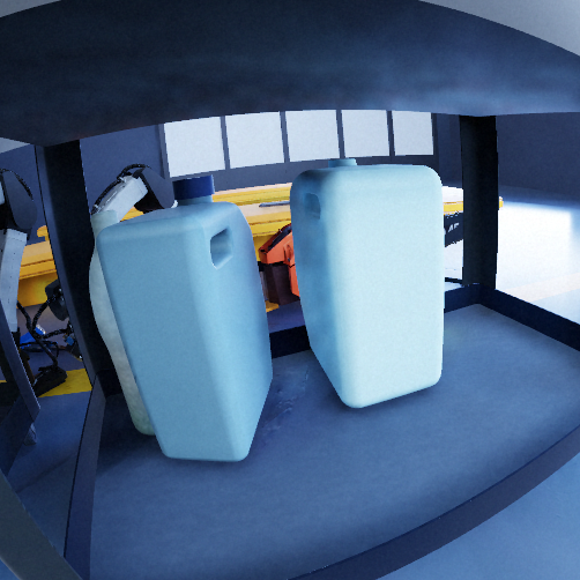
The surface at x=298, y=236 is how far from the camera, in centimeters? Answer in JSON. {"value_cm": 50.8}
The light blue can at x=349, y=292 is how far from the camera, in centimeters? Answer in JSON. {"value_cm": 39.8}
The light blue bottle at x=156, y=295 is how far from the camera, in centimeters? Answer in JSON. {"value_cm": 31.5}
The surface at x=431, y=97 is how far from the camera, in centimeters? Answer in JSON. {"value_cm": 41.8}
The surface at x=518, y=555 is how far from the camera, in centimeters? Answer in JSON. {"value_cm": 27.4}
The surface at x=75, y=374 is how far from the camera, in centimeters? Answer in JSON. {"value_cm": 73.0}
Between the surface at x=99, y=471 and the surface at x=552, y=91, which is nearer the lens? Answer in JSON. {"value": "surface at x=552, y=91"}
Guess how far the surface at x=193, y=220 is from the lens. Give it in centimeters. Answer in JSON. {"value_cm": 29.8}
